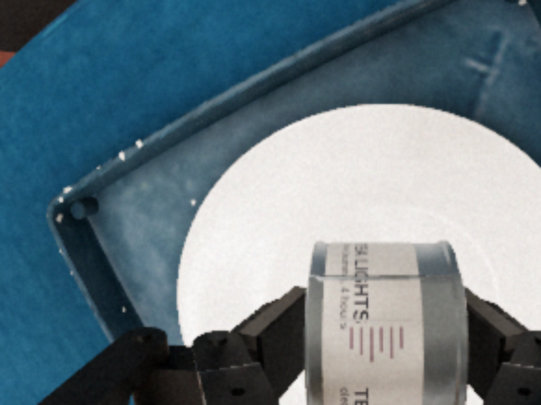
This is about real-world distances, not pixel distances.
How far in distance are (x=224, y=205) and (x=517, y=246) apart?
0.142 m

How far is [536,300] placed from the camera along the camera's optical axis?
21.6 centimetres

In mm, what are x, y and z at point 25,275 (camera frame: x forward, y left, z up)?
(300, 163, -48)

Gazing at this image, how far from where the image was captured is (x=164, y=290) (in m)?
0.272

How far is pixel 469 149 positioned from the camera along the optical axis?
207 millimetres

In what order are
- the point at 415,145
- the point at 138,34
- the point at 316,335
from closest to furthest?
the point at 316,335 → the point at 415,145 → the point at 138,34

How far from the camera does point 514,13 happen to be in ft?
0.673

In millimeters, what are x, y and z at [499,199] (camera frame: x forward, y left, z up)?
(211, -105, 1)

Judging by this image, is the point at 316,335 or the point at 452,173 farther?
the point at 452,173

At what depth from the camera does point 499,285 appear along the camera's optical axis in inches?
8.78

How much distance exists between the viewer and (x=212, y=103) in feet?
0.707

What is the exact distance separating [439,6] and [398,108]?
0.056 meters

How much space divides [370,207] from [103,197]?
14.7 cm

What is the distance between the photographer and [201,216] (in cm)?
23.7

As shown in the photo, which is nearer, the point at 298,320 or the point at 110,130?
the point at 298,320

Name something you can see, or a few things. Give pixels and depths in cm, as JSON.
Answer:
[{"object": "grey can", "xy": [411, 259], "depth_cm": 11.9}]

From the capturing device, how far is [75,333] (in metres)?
0.298

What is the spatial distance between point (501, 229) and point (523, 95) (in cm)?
6.6
